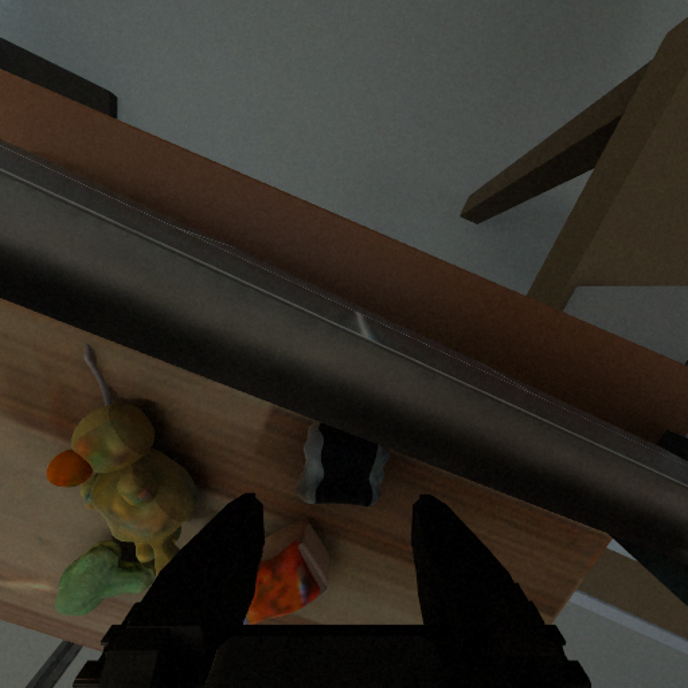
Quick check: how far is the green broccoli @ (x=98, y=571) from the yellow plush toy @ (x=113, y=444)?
Going straight from the green broccoli @ (x=98, y=571) to the yellow plush toy @ (x=113, y=444) covers 76 millimeters.
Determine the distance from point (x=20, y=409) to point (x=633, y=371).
The distance from point (x=20, y=409) to point (x=633, y=371) is 308 millimeters.
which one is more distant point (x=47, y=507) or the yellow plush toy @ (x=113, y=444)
In this photo, of point (x=47, y=507) and the yellow plush toy @ (x=113, y=444), the more distant one is point (x=47, y=507).
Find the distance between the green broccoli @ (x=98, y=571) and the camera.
The depth of the green broccoli @ (x=98, y=571) is 142 millimeters.
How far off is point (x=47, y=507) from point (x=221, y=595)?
The 3D distance between point (x=221, y=595) and point (x=47, y=507) comes to 168 millimeters.
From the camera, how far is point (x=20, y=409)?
From the look of it, point (x=20, y=409) is 148 millimeters from the camera.
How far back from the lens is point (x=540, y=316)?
The estimated depth of point (x=540, y=316) from the camera is 136 millimeters.
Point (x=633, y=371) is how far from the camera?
Looking through the camera, point (x=633, y=371) is about 140 millimeters away.
